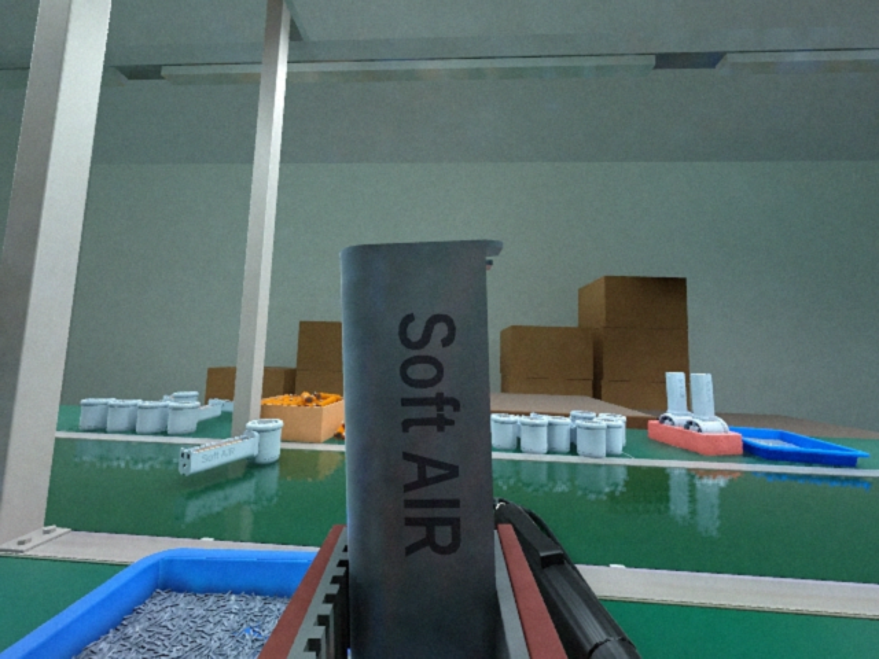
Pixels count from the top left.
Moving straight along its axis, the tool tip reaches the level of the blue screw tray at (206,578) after 150 millimeters.
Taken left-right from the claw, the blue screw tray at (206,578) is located 166 millimeters left.
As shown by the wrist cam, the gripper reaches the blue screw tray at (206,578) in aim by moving down.
